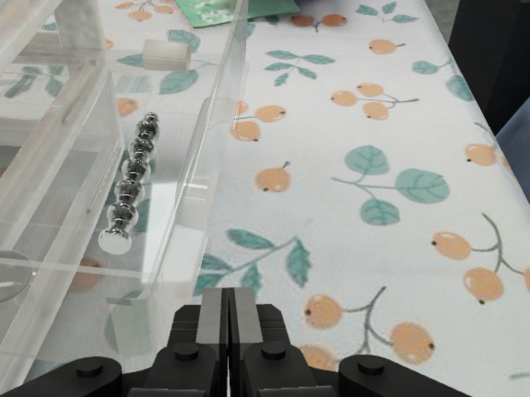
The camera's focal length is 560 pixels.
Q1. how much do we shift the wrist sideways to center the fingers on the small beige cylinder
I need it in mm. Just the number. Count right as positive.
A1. -33

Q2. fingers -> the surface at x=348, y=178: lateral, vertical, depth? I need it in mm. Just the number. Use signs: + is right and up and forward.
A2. [77, 7, 202]

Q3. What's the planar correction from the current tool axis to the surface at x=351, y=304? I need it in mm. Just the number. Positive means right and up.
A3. [62, -42]

